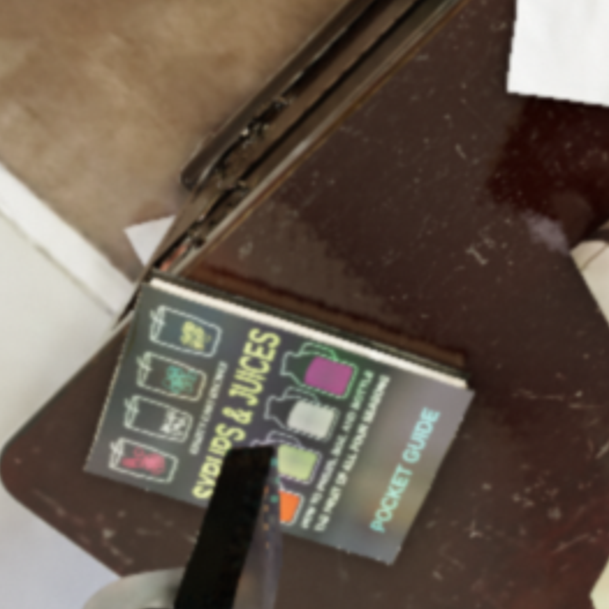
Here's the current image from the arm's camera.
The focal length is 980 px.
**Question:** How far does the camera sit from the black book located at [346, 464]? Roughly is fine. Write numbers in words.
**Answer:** Sixty-five centimetres.

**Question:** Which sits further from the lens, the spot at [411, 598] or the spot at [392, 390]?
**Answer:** The spot at [411, 598].

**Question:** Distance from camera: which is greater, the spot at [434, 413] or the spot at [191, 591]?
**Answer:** The spot at [434, 413].

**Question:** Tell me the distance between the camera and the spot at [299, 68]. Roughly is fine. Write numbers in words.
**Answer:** One hundred twenty-three centimetres.

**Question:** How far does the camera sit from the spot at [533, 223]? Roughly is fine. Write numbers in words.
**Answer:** Sixty centimetres.

